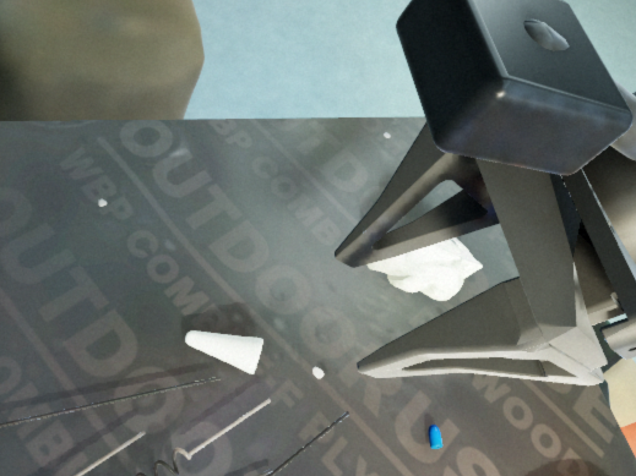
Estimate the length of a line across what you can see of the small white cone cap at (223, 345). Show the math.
True span ≈ 3.4 cm
Endpoints: (187, 333), (259, 357)
Span in the image = sqrt((259 - 187)^2 + (357 - 333)^2) = 76 px
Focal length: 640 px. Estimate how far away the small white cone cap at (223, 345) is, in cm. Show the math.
Depth = focal length * true span / span in the image = 640 * 3.4 / 76 = 28.6 cm
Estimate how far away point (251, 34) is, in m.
1.681
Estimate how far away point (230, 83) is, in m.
1.549
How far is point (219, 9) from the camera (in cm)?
171.0
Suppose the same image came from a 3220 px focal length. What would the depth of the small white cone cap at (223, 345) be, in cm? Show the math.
Depth = focal length * true span / span in the image = 3220 * 3.4 / 76 = 144.1 cm
